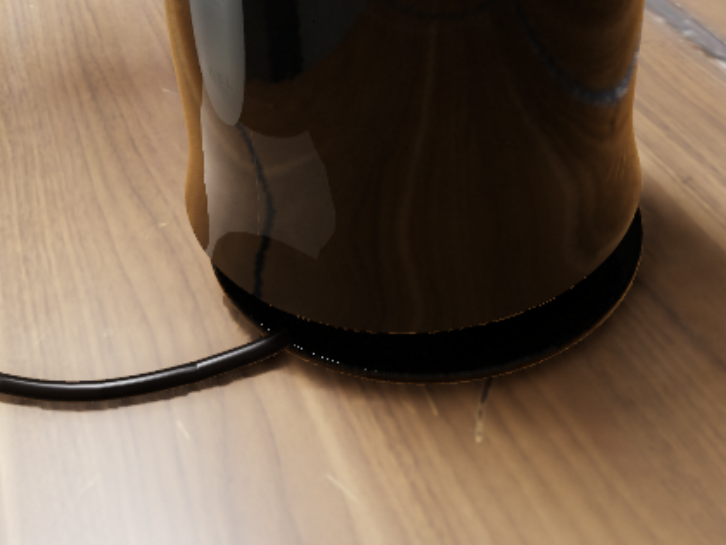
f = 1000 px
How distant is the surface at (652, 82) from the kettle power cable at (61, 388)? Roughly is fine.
A string stretched from the kettle power cable at (61, 388) to the surface at (652, 82) would measure 0.31 m.

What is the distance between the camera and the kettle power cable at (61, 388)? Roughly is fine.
In camera coordinates, the kettle power cable at (61, 388) has a depth of 0.35 m.

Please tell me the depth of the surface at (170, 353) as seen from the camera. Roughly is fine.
The distance from the camera to the surface at (170, 353) is 0.37 m.

